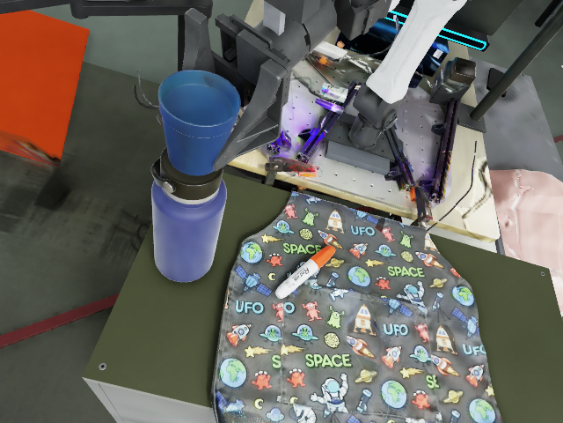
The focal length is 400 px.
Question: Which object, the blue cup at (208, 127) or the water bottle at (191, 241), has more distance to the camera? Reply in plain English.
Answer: My answer is the water bottle.

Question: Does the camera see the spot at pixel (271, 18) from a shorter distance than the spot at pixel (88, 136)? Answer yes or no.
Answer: Yes.

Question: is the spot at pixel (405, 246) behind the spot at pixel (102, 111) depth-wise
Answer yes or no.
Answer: No.

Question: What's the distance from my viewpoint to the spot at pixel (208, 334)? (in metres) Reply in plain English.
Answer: I'd estimate 0.576 m.

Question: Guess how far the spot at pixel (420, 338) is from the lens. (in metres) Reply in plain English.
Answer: About 0.645 m.

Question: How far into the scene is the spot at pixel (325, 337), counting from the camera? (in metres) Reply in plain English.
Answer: Roughly 0.612 m from the viewpoint.

